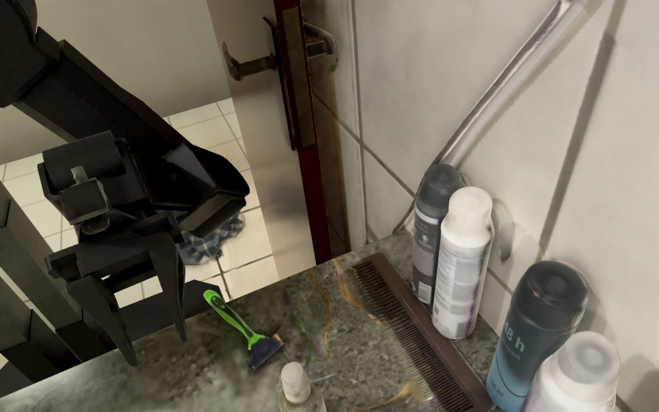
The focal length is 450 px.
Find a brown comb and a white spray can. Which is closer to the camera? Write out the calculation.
Brown comb: pixel (380, 263), depth ≈ 51.7 cm
White spray can: pixel (461, 279), depth ≈ 37.8 cm
Comparison: 37.8 < 51.7
Closer to the camera: white spray can
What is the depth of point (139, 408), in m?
0.421
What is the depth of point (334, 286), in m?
0.504
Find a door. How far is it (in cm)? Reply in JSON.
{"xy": [260, 28], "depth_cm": 54.9}
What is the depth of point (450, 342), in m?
0.435
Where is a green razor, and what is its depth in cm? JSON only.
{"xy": [259, 352], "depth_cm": 43.7}
